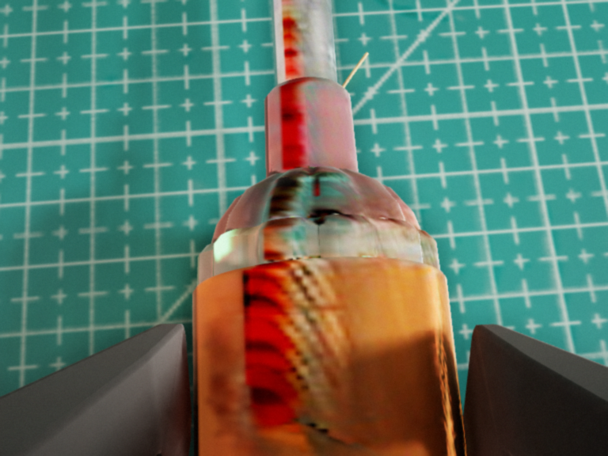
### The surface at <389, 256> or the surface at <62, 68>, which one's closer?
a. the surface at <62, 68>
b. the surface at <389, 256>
b. the surface at <389, 256>

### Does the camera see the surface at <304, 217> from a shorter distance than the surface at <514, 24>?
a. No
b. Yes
b. Yes

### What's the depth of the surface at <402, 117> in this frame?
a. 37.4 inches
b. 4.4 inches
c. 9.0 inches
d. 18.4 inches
b. 4.4 inches

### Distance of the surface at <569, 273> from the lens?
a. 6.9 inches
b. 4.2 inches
b. 4.2 inches

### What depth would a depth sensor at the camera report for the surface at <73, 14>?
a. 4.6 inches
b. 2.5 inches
a. 4.6 inches

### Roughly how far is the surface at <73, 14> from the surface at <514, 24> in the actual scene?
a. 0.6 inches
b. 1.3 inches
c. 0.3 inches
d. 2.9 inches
d. 2.9 inches

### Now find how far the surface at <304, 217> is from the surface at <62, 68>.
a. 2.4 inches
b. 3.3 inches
a. 2.4 inches

